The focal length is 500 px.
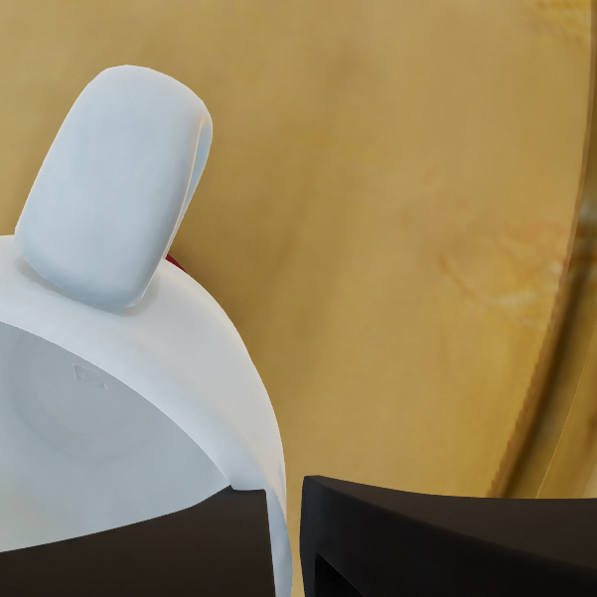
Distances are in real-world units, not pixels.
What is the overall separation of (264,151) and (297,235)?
31mm

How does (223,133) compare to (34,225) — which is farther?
(223,133)

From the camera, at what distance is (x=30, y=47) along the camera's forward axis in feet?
0.44

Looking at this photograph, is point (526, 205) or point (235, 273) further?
point (526, 205)

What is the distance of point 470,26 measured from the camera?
187 millimetres

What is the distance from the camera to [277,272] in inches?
6.68

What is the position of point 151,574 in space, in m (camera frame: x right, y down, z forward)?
(-0.006, 0.013, 0.020)

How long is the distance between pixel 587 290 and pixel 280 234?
0.14 meters

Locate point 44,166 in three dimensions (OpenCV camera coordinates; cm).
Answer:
(-3.2, -1.7, 5.6)

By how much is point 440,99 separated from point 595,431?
0.469 ft

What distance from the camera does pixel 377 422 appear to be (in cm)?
18.9

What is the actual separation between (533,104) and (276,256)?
14.2cm

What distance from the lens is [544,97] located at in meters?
0.20

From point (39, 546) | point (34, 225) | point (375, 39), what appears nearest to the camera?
point (39, 546)

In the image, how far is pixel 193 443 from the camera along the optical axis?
14.2 cm

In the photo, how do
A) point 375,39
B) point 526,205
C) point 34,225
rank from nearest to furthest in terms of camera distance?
point 34,225
point 375,39
point 526,205

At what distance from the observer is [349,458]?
18.7 cm

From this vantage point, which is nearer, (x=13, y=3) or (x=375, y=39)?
(x=13, y=3)

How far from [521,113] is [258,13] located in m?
0.12

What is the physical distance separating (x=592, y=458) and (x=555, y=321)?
72 mm

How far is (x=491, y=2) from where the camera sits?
19.0cm

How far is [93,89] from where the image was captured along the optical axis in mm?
63

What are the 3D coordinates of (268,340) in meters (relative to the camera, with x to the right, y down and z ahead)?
(-0.010, 0.014, 0.171)
